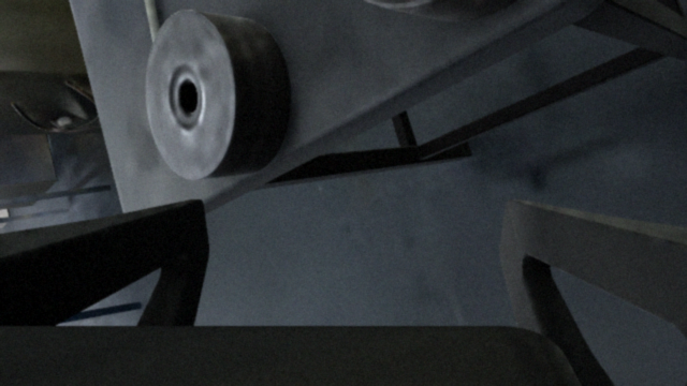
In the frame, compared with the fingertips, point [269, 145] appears higher.
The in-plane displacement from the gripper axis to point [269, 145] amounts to 2 inches to the left and 2 inches down.
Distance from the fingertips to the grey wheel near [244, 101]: 7 inches.
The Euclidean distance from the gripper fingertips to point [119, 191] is 16 inches.
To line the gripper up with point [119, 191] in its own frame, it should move 8 inches to the left and 6 inches down.
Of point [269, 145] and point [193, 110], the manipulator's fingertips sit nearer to point [269, 145].
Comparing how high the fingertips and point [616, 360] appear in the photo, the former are higher.
